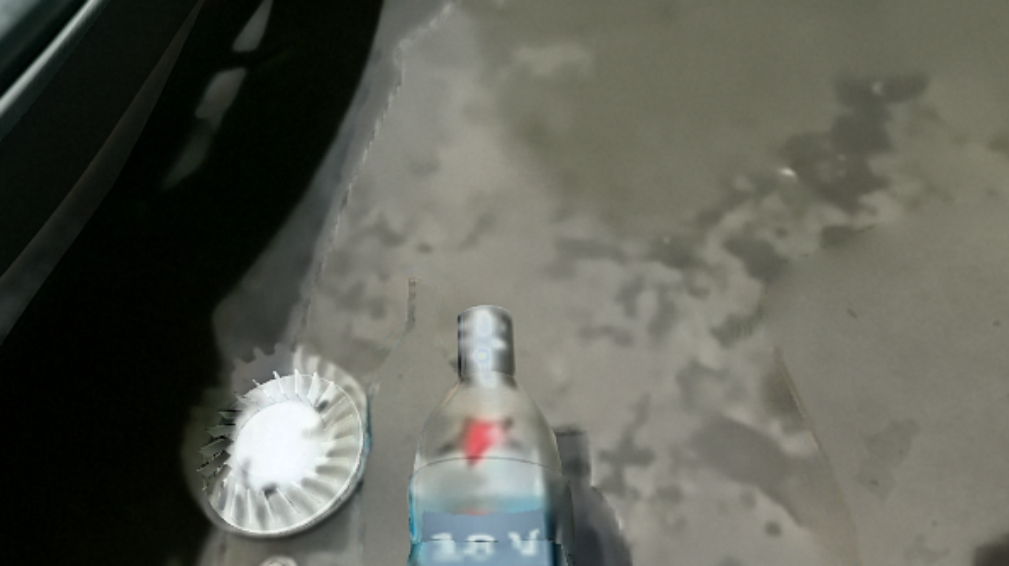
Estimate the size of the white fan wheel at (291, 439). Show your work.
Real size: about 11.5 cm
Opposite edges: (218, 513), (341, 389)
Apparent size = sqrt((341 - 218)^2 + (513 - 389)^2) = 175 px
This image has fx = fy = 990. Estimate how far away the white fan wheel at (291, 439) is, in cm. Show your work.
Depth = focal length * real size / apparent size = 990 * 11.5 / 175 = 65.1 cm
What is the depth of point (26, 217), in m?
0.420
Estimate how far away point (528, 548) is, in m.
0.359
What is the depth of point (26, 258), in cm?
52.4
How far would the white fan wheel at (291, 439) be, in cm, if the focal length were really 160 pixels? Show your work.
Depth = focal length * real size / apparent size = 160 * 11.5 / 175 = 10.5 cm
